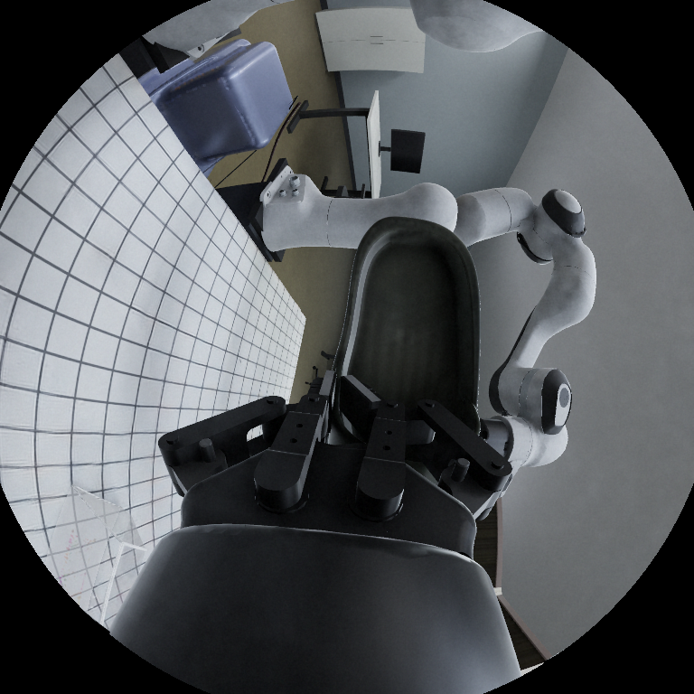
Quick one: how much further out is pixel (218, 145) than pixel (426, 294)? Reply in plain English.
190 millimetres more distance.
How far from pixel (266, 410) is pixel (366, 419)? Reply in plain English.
Somewhere around 48 millimetres.
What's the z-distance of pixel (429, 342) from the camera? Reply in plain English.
It's 168 millimetres away.
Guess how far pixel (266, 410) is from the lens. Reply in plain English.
Its depth is about 101 millimetres.
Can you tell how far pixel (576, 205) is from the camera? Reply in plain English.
About 317 millimetres.
